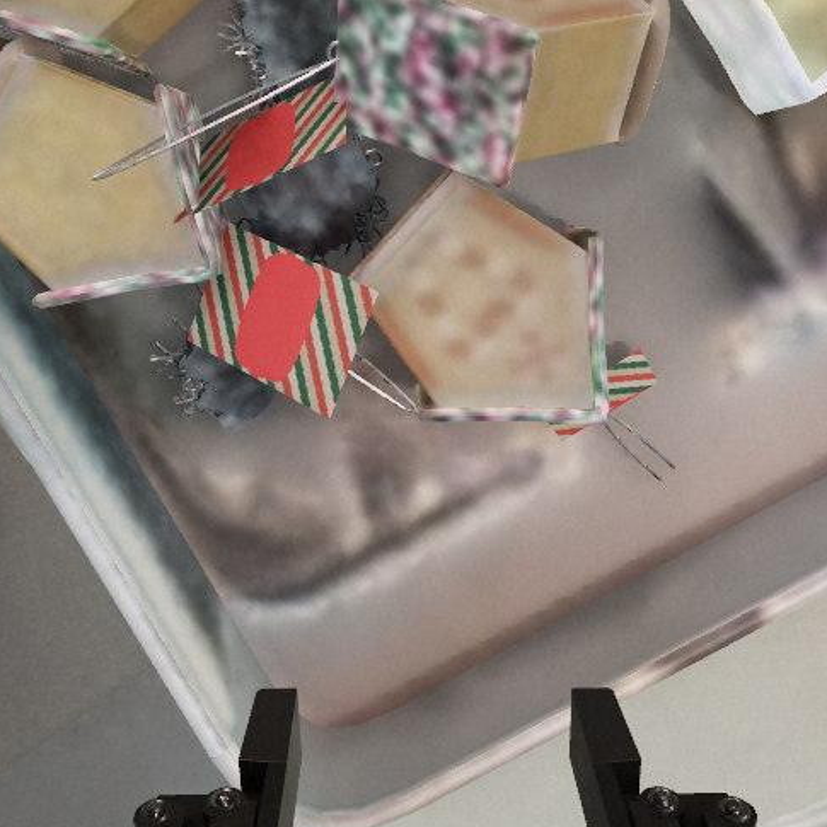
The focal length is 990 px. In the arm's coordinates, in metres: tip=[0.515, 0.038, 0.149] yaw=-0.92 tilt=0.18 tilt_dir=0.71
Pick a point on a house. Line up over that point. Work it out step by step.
House: at (778, 24)
Spot straight below the gripper: (419, 506)
Offset right in the picture ~ 0.092 m
Offset up in the picture ~ 0.144 m
Picture right, in the arm's axes = (cos(yaw), sin(yaw)) = (cos(-0.92), sin(-0.92)) = (0.606, -0.796)
Picture up, in the arm's axes = (-sin(yaw), cos(yaw)) = (0.796, 0.606)
Move = offset right * picture right + offset up * picture up = 0.092 * (0.606, -0.796) + 0.144 * (0.796, 0.606) = (0.170, 0.014) m
Goal = tip + move = (0.515, 0.038) + (0.170, 0.014) = (0.685, 0.052) m
Length of the move = sqrt(0.170**2 + 0.014**2) = 0.171 m
Lined up before the move (within 0.02 m)? 0.171 >= 0.02, so no
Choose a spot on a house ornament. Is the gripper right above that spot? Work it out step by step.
House ornament: at (471, 21)
Spot straight below the gripper: (419, 506)
Offset right in the picture ~ 0.009 m
Offset up in the picture ~ 0.139 m
Picture right, in the arm's axes = (cos(yaw), sin(yaw)) = (cos(-0.92), sin(-0.92)) = (0.606, -0.796)
Picture up, in the arm's axes = (-sin(yaw), cos(yaw)) = (0.796, 0.606)
Move = offset right * picture right + offset up * picture up = 0.009 * (0.606, -0.796) + 0.139 * (0.796, 0.606) = (0.116, 0.077) m
Goal = tip + move = (0.515, 0.038) + (0.116, 0.077) = (0.631, 0.115) m
Length of the move = sqrt(0.116**2 + 0.077**2) = 0.139 m
Lined up (within 0.02 m)? 0.139 >= 0.02, so no
